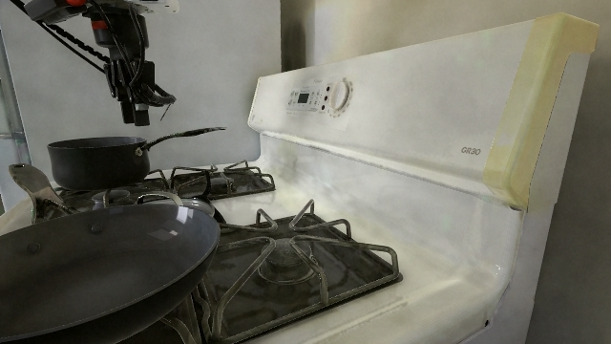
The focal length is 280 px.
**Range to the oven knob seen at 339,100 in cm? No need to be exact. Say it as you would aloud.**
Forty-eight centimetres

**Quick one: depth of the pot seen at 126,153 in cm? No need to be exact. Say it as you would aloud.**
Fifty-five centimetres

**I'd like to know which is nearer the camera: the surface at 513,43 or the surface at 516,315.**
The surface at 513,43

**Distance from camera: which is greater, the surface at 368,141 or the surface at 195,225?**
The surface at 368,141

